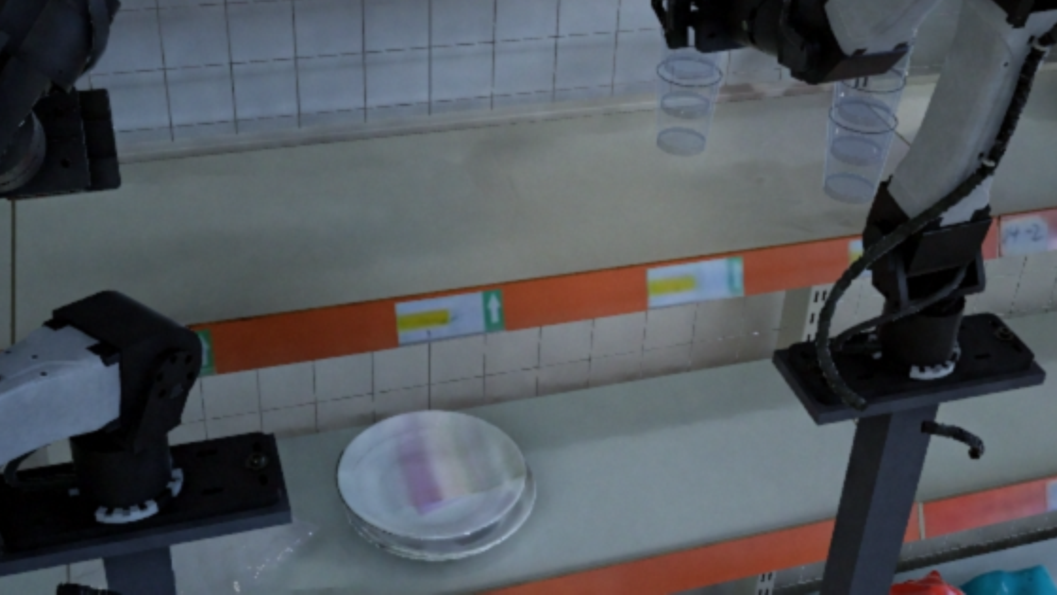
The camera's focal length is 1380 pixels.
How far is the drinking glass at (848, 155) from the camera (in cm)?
133.5
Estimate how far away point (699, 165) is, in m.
1.42
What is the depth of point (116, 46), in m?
1.34
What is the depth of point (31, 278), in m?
1.18
